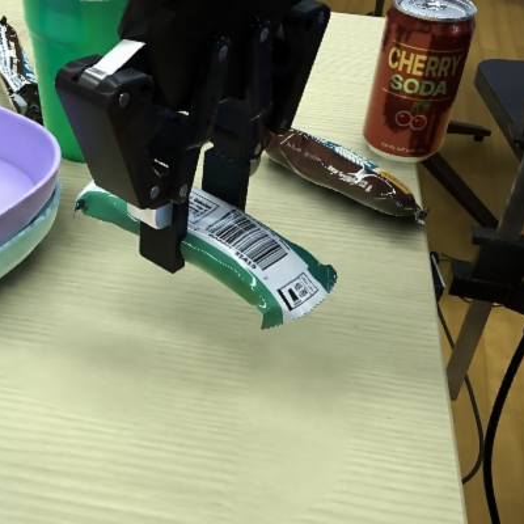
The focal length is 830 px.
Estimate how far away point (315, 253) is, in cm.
49.0
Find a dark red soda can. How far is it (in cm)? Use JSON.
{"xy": [398, 121], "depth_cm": 56.3}
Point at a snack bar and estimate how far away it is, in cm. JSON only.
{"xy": [328, 172], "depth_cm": 52.6}
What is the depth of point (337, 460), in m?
0.364
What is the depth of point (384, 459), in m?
0.366
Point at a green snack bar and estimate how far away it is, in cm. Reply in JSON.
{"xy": [295, 292], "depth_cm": 34.8}
